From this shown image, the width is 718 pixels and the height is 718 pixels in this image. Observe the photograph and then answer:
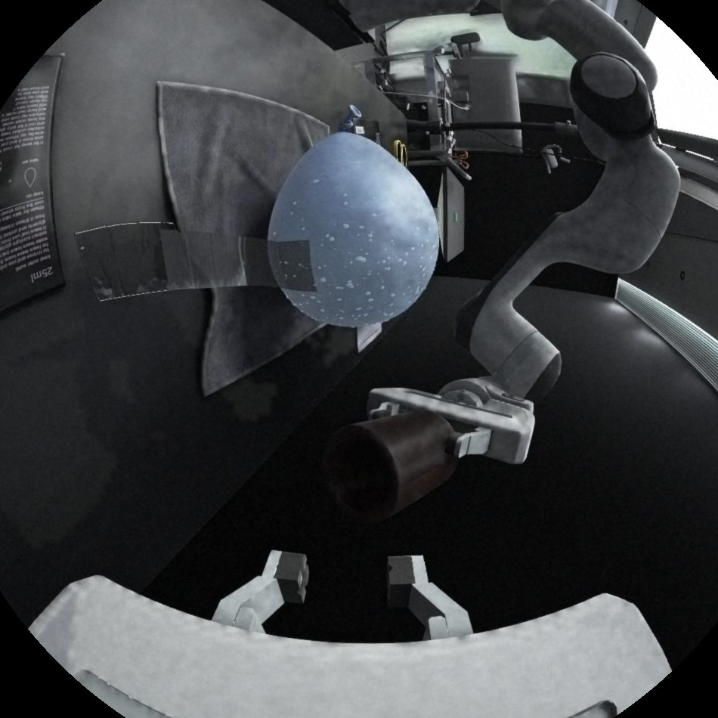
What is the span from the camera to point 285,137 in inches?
11.56

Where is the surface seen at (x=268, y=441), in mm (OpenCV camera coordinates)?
(-118, 108, 374)

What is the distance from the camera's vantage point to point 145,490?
0.678ft

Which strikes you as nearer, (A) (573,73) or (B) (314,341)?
(A) (573,73)

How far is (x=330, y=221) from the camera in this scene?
8.78 inches

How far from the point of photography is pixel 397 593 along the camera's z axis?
92 mm

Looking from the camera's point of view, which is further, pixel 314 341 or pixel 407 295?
pixel 314 341

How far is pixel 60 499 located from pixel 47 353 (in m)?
0.108

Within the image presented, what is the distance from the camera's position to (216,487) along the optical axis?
29.1 centimetres

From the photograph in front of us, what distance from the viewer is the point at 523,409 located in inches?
11.85

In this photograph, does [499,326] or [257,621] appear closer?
[257,621]

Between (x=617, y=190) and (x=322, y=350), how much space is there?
1.543 ft

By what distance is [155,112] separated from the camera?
0.148 metres

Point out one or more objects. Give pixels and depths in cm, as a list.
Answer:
- blue balloon (365, 245): 22.8 cm

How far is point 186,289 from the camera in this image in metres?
0.233

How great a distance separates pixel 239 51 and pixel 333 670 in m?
0.448

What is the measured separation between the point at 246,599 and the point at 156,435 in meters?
0.197

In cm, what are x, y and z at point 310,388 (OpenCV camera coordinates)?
(-7.4, 4.4, 45.6)
